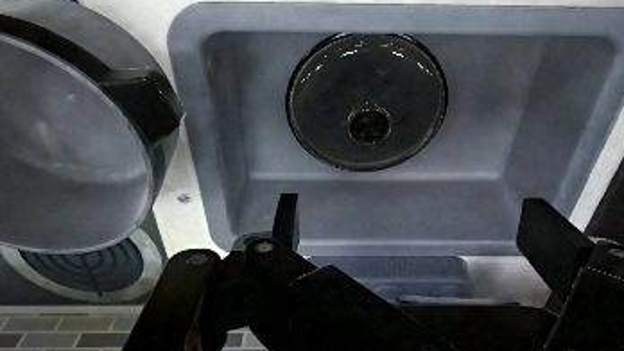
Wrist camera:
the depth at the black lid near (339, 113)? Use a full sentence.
In camera coordinates, the black lid near (339, 113) has a depth of 11.6in.
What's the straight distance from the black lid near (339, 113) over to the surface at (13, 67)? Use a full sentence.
A string stretched from the black lid near (339, 113) to the surface at (13, 67) would measure 7.6in.
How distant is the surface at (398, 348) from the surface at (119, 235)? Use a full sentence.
Taking depth into account, the surface at (119, 235) and the surface at (398, 348) are 7.2in apart.
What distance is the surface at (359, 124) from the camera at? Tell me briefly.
The camera is separated from the surface at (359, 124) by 11.2in.
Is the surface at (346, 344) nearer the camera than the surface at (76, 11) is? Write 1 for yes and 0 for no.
1
